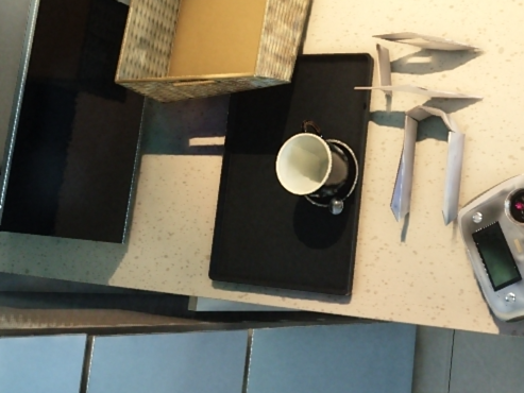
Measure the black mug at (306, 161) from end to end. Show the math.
Physical size ≈ 10.2 cm
Opposite edges: (287, 142), (336, 192)
Apparent size = √((336 − 287)² + (192 − 142)²) = 70 px
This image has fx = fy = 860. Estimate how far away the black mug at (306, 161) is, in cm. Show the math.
Depth = focal length × physical size / apparent size = 860 × 10.2 / 70 = 125.3 cm
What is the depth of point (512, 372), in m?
1.974
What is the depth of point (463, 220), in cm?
116.1
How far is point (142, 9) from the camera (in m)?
1.390
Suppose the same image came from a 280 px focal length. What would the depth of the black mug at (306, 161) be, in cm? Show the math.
Depth = focal length × physical size / apparent size = 280 × 10.2 / 70 = 40.8 cm
